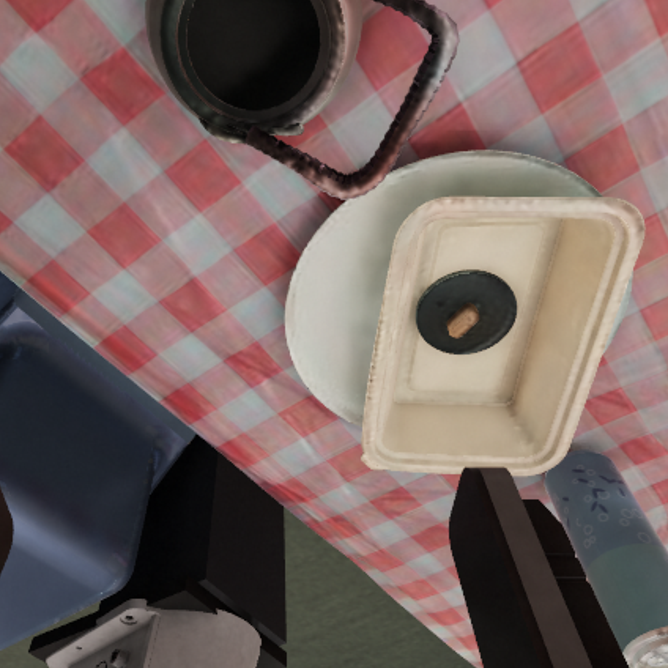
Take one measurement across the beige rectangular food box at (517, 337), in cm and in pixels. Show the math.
Actual span ≈ 12.4 cm
Opposite edges: (379, 312), (603, 353)
Apparent span = √((603 - 379)² + (353 - 312)²) = 228 px
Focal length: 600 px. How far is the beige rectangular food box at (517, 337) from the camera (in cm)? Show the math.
Depth = focal length · actual span / apparent span = 600 · 12.4 / 228 = 32.6 cm
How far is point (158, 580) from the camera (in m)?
0.60
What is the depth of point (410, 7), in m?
0.22
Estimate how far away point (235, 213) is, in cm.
34.9
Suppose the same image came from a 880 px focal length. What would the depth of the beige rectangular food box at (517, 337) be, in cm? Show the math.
Depth = focal length · actual span / apparent span = 880 · 12.4 / 228 = 47.9 cm
